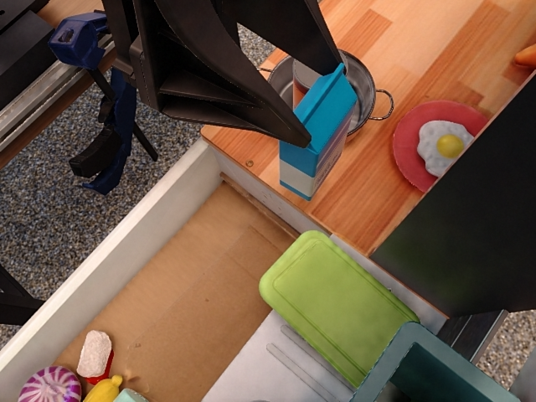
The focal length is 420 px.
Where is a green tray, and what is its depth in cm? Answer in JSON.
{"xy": [310, 268], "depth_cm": 34.9}
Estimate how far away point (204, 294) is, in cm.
45.9
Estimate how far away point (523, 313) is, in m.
0.838
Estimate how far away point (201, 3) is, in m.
0.151
